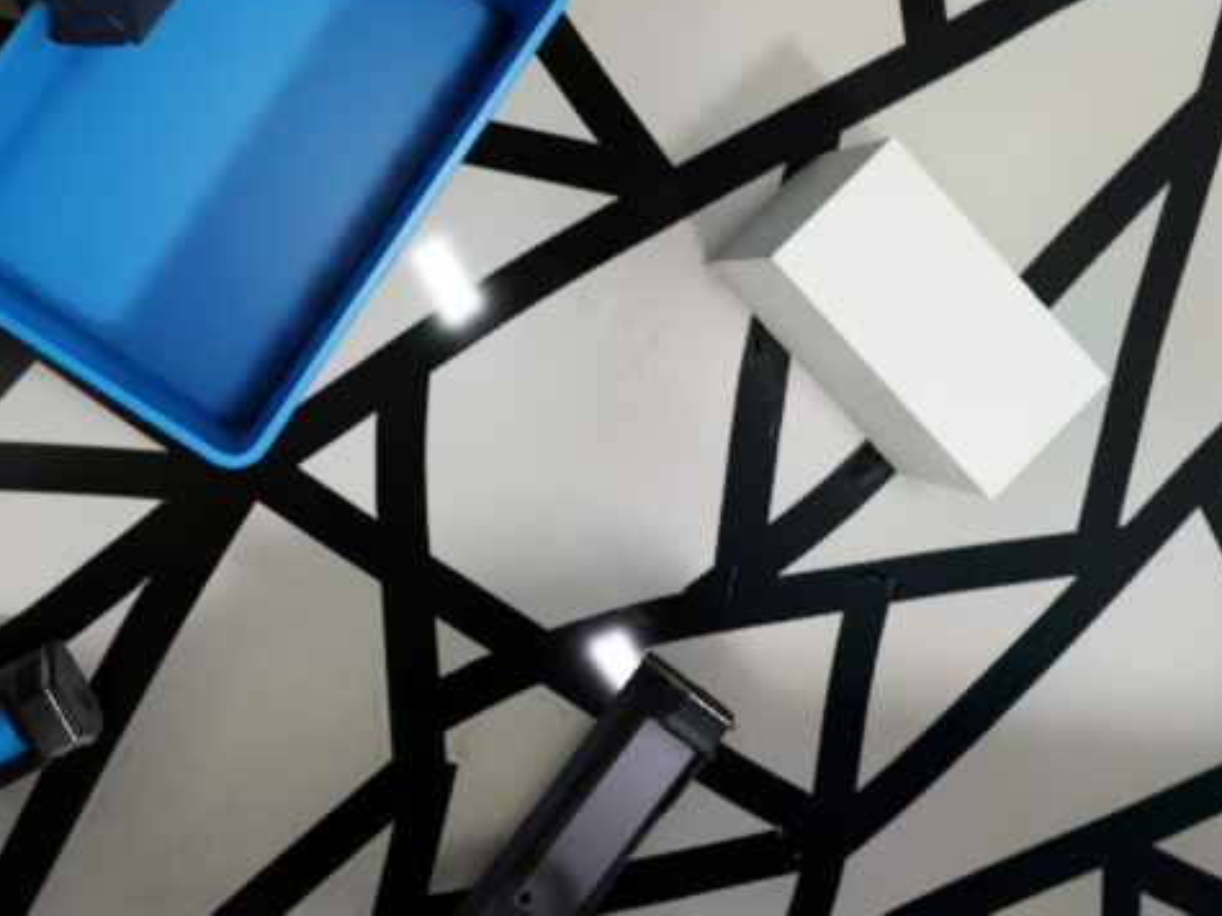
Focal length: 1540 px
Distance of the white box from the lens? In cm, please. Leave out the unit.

50.5

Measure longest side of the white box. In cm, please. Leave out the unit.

12.6

